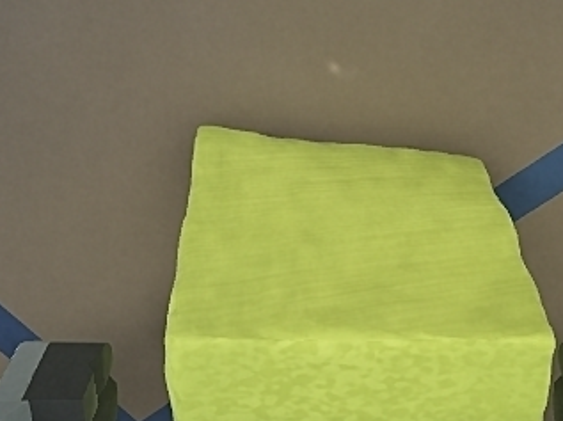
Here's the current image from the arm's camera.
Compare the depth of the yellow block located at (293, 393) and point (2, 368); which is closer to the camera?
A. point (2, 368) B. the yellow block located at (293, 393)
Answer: B
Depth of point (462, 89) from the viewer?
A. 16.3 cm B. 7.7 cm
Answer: A
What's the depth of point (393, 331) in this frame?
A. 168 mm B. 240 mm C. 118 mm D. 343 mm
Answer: C
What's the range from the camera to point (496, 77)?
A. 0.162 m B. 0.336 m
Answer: A
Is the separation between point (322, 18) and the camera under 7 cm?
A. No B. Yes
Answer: A
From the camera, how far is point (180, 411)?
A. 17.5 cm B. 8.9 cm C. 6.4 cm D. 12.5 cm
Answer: D
